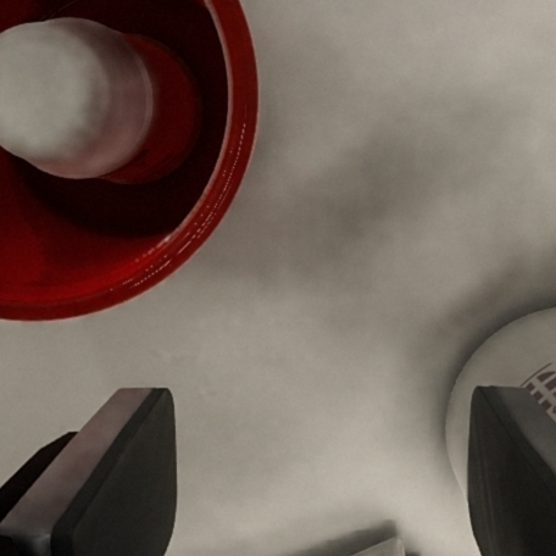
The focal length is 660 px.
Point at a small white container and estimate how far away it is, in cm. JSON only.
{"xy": [138, 101], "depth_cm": 15.1}
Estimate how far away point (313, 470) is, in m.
0.226
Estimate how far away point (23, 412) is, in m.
0.221
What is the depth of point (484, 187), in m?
0.213
